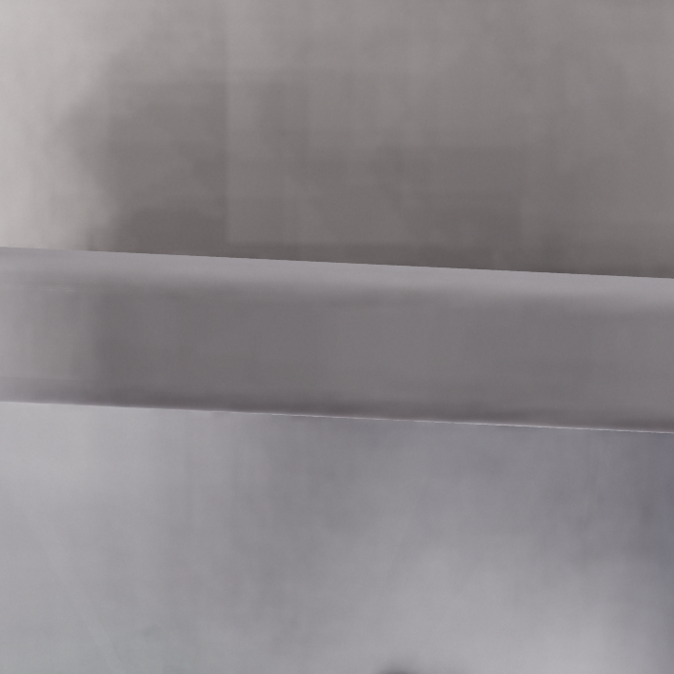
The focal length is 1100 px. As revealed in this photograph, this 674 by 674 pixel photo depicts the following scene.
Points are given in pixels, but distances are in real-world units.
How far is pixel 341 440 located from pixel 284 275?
81mm

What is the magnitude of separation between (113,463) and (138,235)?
3.39 inches

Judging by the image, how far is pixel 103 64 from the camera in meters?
0.10

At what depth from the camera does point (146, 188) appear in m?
0.11

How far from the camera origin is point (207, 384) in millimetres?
112

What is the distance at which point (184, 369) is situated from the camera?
4.37 inches

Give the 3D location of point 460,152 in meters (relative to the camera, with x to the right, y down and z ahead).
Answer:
(0.012, -0.018, 0.106)

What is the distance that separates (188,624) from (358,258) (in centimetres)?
11.1

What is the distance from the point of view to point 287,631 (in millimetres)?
200

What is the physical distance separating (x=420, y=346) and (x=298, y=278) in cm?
1.4

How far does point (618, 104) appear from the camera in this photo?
10.4 centimetres

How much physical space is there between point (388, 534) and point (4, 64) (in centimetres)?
11.4

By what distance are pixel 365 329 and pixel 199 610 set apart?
0.10 metres

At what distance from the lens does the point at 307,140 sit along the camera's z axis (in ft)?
0.35

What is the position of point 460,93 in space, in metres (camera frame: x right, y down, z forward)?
(0.012, -0.023, 0.104)

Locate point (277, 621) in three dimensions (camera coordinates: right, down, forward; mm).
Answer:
(-10, 50, 199)

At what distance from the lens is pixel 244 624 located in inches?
7.85

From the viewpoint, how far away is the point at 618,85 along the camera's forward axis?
0.338ft
